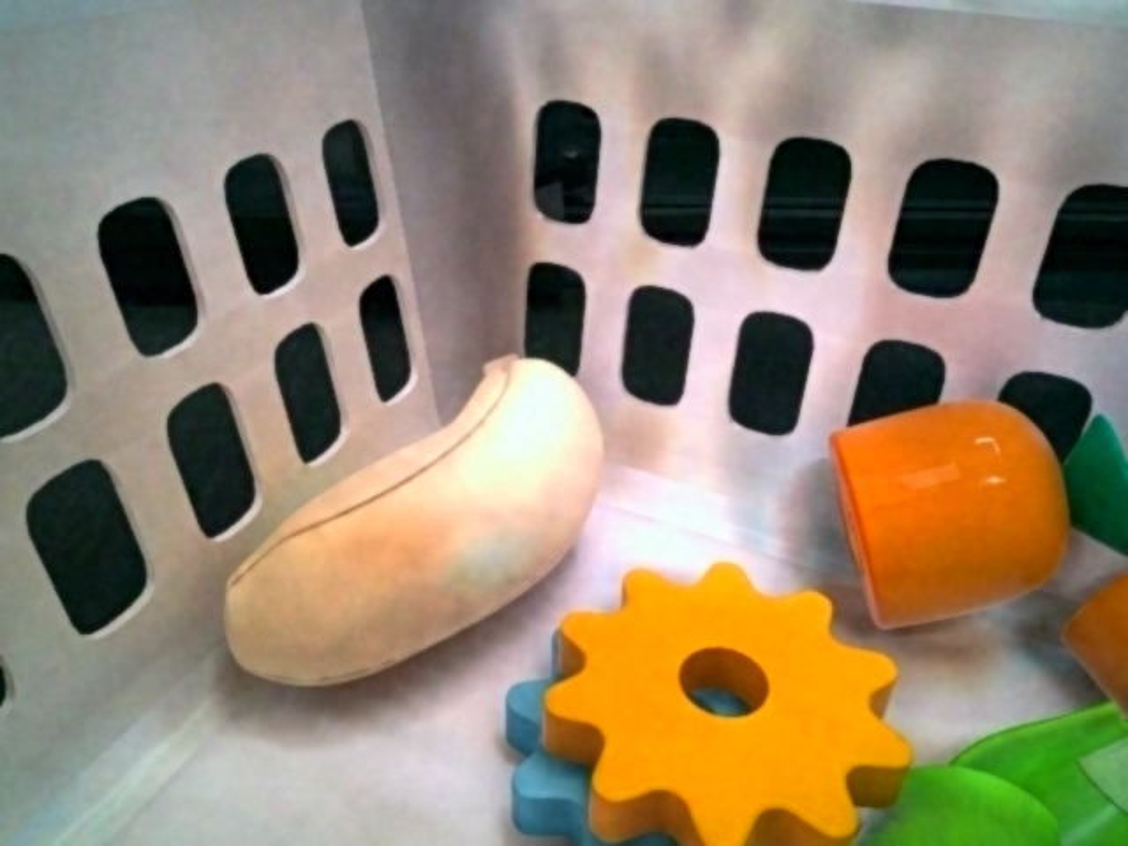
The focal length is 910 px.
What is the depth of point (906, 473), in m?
0.149
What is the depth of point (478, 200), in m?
0.199
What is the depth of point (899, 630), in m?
0.172
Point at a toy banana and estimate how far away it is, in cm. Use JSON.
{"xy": [420, 506], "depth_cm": 14.7}
